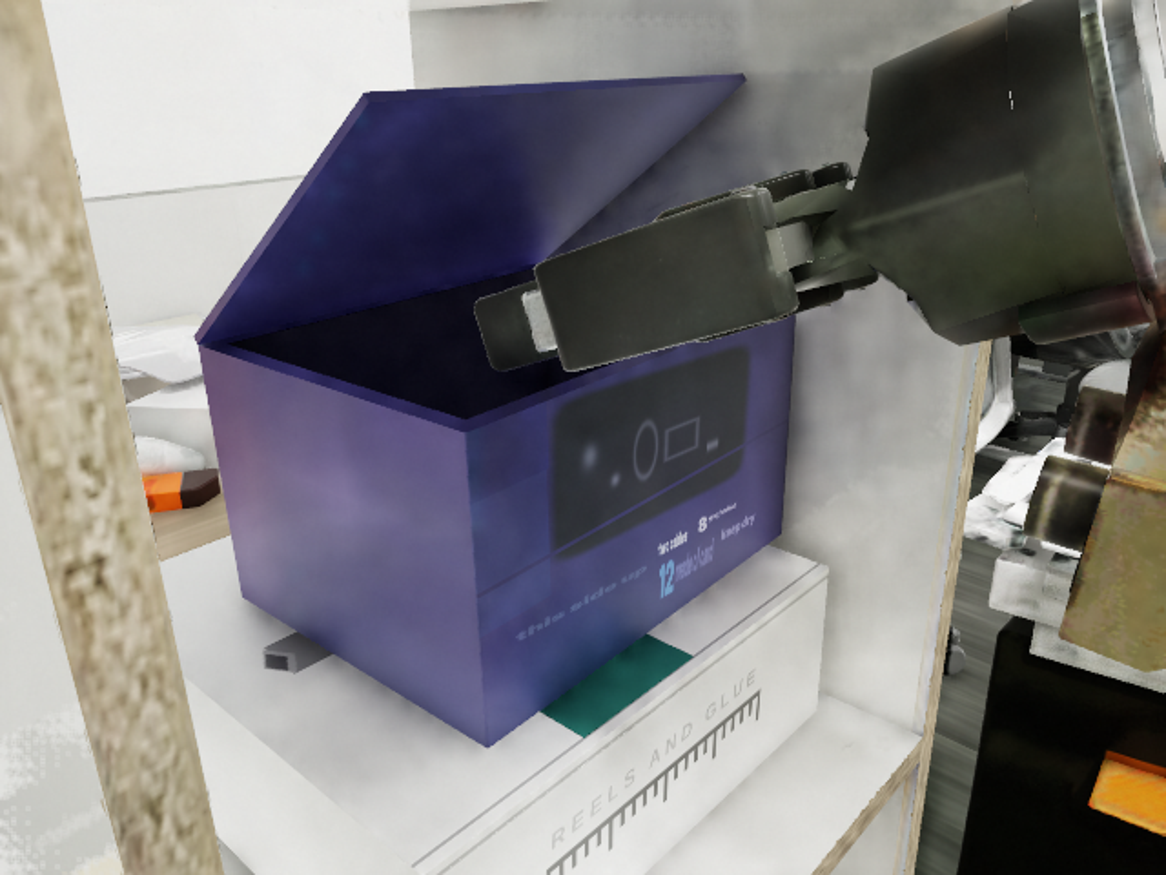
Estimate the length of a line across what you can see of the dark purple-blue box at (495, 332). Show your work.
Real size ≈ 18.6 cm
Edge pixels: (451, 87), (562, 694)
Size in the image = √((562 - 451)² + (694 - 87)²) = 617 px
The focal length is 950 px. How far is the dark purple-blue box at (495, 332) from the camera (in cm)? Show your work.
Depth = focal length · real size / size in the image = 950 · 18.6 / 617 = 28.6 cm
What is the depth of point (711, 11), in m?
0.358
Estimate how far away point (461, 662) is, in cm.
28.0
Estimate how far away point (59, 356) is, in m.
0.102
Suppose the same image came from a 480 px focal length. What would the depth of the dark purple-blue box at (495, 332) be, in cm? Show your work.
Depth = focal length · real size / size in the image = 480 · 18.6 / 617 = 14.5 cm
